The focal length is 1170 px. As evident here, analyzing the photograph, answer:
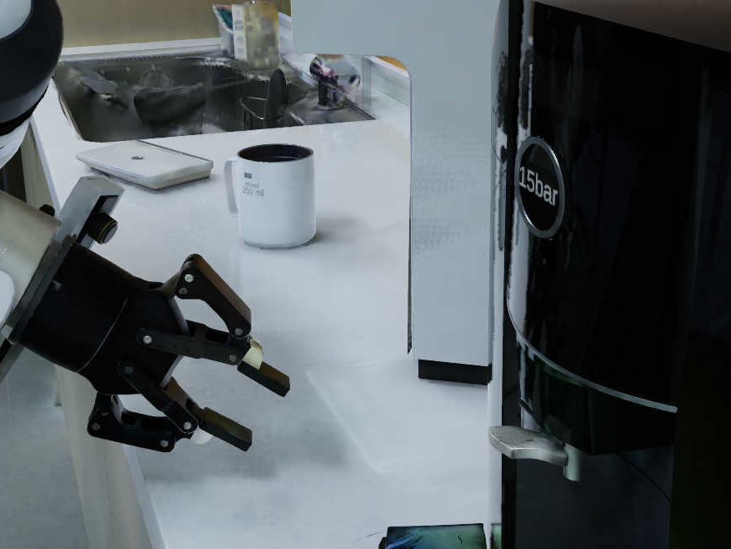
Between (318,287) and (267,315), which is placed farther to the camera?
(318,287)

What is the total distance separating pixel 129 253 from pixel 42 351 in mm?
524

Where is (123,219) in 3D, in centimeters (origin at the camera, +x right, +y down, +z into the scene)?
(-28.1, -6.3, 134.8)

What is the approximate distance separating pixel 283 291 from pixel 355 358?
172 millimetres

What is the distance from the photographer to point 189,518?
74.4 centimetres

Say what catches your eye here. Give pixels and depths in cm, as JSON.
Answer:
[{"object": "clear soap bottle", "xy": [259, 26], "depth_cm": 230.8}, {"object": "white mug", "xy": [288, 205], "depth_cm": 123.0}]

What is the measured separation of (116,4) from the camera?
2.569 metres

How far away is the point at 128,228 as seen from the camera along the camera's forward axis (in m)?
1.318

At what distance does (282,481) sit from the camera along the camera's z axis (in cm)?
78.8

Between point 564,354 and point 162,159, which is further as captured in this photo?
point 162,159

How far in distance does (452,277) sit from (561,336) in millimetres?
425

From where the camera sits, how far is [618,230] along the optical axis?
0.427 metres

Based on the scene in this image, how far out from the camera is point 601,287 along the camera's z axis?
1.444 ft

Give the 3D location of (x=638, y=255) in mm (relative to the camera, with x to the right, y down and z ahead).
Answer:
(97, -7, 422)

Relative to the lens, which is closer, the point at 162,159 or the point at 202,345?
the point at 202,345

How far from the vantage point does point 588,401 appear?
0.460 metres

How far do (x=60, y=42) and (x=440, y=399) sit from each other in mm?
403

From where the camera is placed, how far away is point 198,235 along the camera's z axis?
1.291 meters
